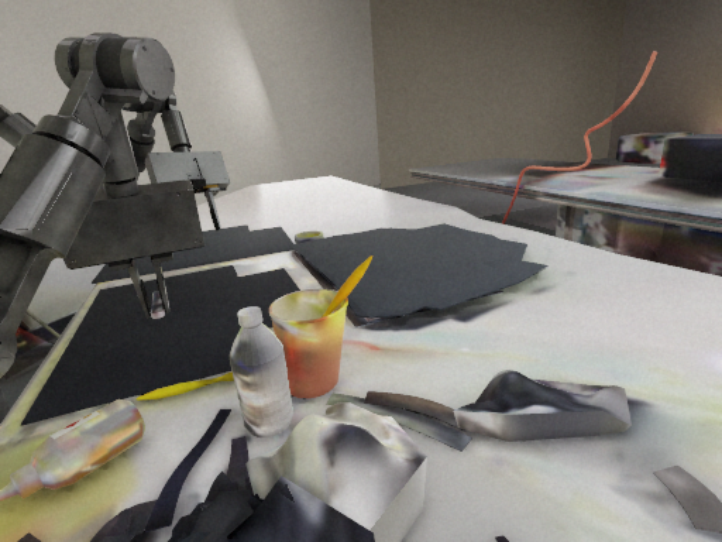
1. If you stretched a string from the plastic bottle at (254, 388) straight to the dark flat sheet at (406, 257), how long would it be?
Around 0.689 m
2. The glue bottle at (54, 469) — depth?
Around 0.455 m
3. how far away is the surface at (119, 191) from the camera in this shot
Around 0.499 m
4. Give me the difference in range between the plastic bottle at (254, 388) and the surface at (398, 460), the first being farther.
Around 0.122 m
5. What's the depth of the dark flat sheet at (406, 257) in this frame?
Around 1.117 m
